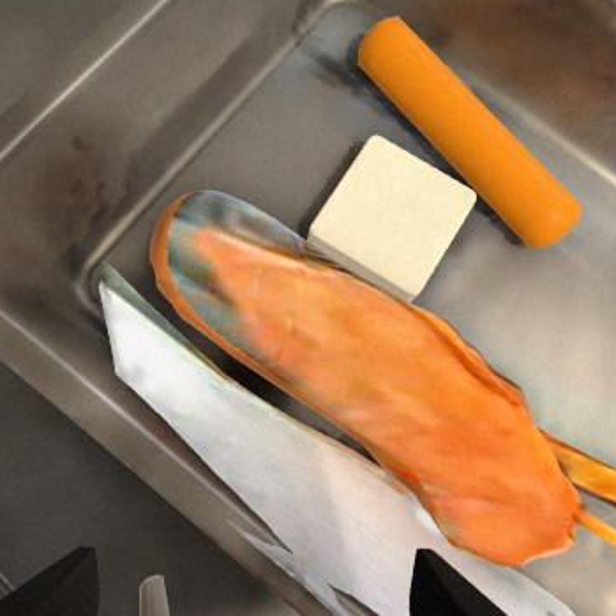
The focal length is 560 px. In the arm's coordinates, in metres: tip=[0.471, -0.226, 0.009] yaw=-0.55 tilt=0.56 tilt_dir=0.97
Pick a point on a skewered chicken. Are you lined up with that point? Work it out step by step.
Skewered chicken: at (281, 315)
Spot straight below the gripper: (256, 552)
Error right in the picture ≈ 0.004 m
Error up in the picture ≈ 0.065 m
Picture right, in the arm's axes = (cos(yaw), sin(yaw)) = (cos(-0.55), sin(-0.55)) = (0.853, -0.523)
Picture up, in the arm's axes = (-sin(yaw), cos(yaw)) = (0.523, 0.853)
Move = error right · picture right + error up · picture up = 0.004 · (0.853, -0.523) + 0.065 · (0.523, 0.853) = (0.037, 0.053) m
New position = tip + move = (0.471, -0.226) + (0.037, 0.053) = (0.508, -0.173) m
Distance to move = √(0.037² + 0.053²) = 0.065 m
Lined up (within 0.02 m)? 0.065 ≥ 0.02, so no
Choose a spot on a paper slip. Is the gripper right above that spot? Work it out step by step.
Paper slip: at (269, 466)
Spot straight below the gripper: (256, 552)
Error right in the picture ≈ 0.002 m
Error up in the picture ≈ 0.019 m
Picture right, in the arm's axes = (cos(yaw), sin(yaw)) = (cos(-0.55), sin(-0.55)) = (0.853, -0.523)
Picture up, in the arm's axes = (-sin(yaw), cos(yaw)) = (0.523, 0.853)
Move = error right · picture right + error up · picture up = 0.002 · (0.853, -0.523) + 0.019 · (0.523, 0.853) = (0.012, 0.015) m
New position = tip + move = (0.471, -0.226) + (0.012, 0.015) = (0.483, -0.211) m
Distance to move = √(0.012² + 0.015²) = 0.019 m
Lined up (within 0.02 m)? 0.019 < 0.02, so yes
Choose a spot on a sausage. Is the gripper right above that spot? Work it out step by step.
Sausage: at (447, 103)
Spot straight below the gripper: (256, 552)
Error right in the picture ≈ 0.057 m
Error up in the picture ≈ 0.139 m
Picture right, in the arm's axes = (cos(yaw), sin(yaw)) = (cos(-0.55), sin(-0.55)) = (0.853, -0.523)
Picture up, in the arm's axes = (-sin(yaw), cos(yaw)) = (0.523, 0.853)
Move = error right · picture right + error up · picture up = 0.057 · (0.853, -0.523) + 0.139 · (0.523, 0.853) = (0.121, 0.089) m
New position = tip + move = (0.471, -0.226) + (0.121, 0.089) = (0.592, -0.137) m
Distance to move = √(0.121² + 0.089²) = 0.150 m
Lined up (within 0.02 m)? 0.150 ≥ 0.02, so no
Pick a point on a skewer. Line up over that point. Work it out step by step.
Skewer: at (579, 516)
Spot straight below the gripper: (256, 552)
Error right in the picture ≈ 0.090 m
Error up in the picture ≈ 0.008 m
Picture right, in the arm's axes = (cos(yaw), sin(yaw)) = (cos(-0.55), sin(-0.55)) = (0.853, -0.523)
Picture up, in the arm's axes = (-sin(yaw), cos(yaw)) = (0.523, 0.853)
Move = error right · picture right + error up · picture up = 0.090 · (0.853, -0.523) + 0.008 · (0.523, 0.853) = (0.081, -0.040) m
New position = tip + move = (0.471, -0.226) + (0.081, -0.040) = (0.552, -0.266) m
Distance to move = √(0.081² + (-0.040)²) = 0.090 m
Lined up to begin with (within 0.02 m)? 0.090 ≥ 0.02, so no
